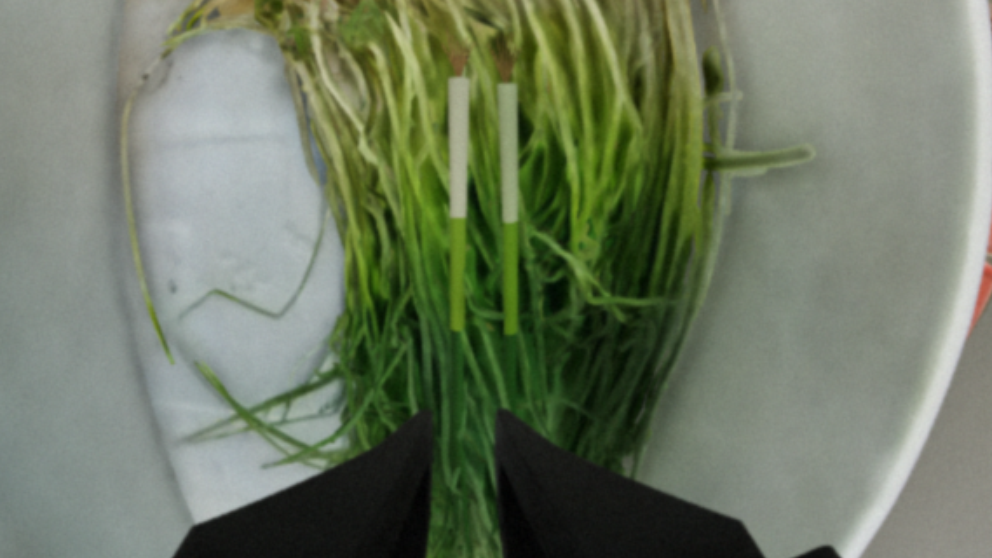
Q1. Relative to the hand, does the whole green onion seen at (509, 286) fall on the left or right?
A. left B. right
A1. B

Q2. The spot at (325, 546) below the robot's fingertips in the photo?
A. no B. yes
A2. B

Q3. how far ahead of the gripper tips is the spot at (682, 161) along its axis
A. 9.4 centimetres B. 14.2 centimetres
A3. A

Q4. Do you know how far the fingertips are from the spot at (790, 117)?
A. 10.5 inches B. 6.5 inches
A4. B

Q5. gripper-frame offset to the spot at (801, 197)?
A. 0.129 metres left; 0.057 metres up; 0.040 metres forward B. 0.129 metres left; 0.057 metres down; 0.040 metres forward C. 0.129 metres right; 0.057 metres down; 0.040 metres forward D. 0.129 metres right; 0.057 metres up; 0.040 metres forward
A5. D

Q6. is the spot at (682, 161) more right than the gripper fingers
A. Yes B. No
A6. A

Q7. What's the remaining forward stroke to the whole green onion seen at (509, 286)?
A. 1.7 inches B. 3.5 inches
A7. B

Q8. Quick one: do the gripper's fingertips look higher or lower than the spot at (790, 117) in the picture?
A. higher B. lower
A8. B

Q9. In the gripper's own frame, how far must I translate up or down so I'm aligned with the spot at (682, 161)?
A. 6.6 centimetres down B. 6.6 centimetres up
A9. B

